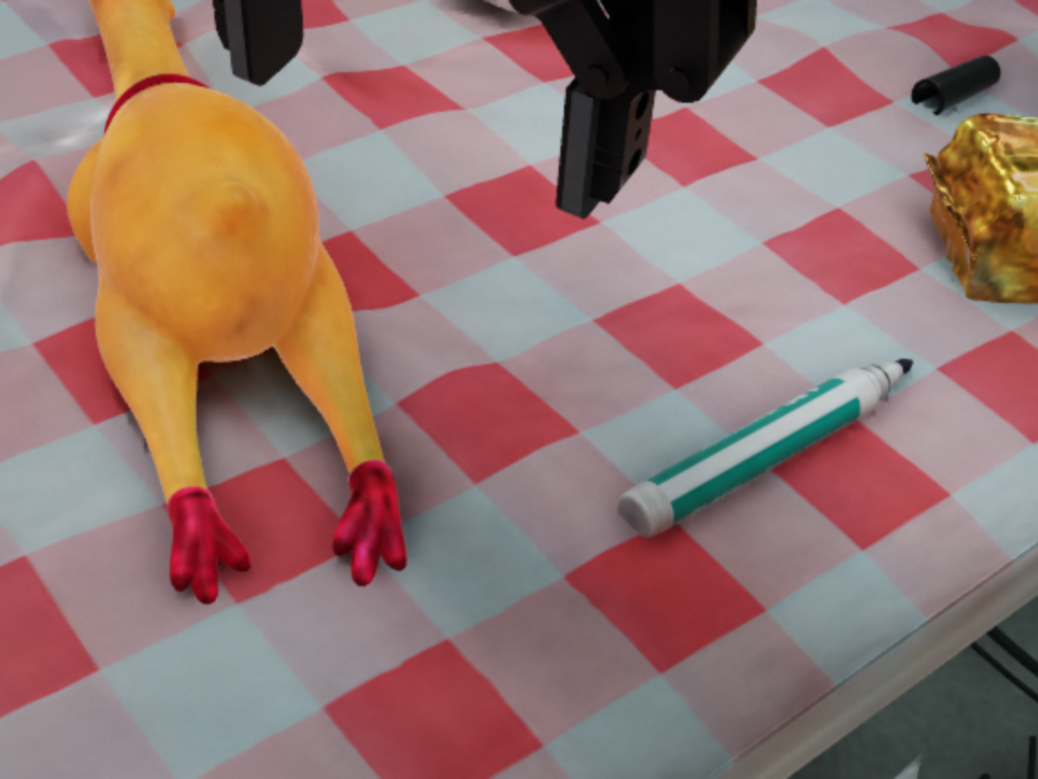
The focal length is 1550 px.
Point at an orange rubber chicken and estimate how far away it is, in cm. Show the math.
Location: (195, 222)
Edge pixels: (95, 326), (335, 265)
Apparent size = sqrt((335 - 95)^2 + (326 - 265)^2) = 248 px
Actual size ≈ 7.5 cm
Distance from the camera = focal length * actual size / apparent size = 1550 * 7.5 / 248 = 46.9 cm
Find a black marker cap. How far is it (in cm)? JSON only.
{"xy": [954, 82], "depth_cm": 63.4}
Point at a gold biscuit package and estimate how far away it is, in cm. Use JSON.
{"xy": [1028, 247], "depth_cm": 52.8}
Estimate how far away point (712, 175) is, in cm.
58.6
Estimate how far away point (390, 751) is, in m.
0.38
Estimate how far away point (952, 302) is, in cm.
54.2
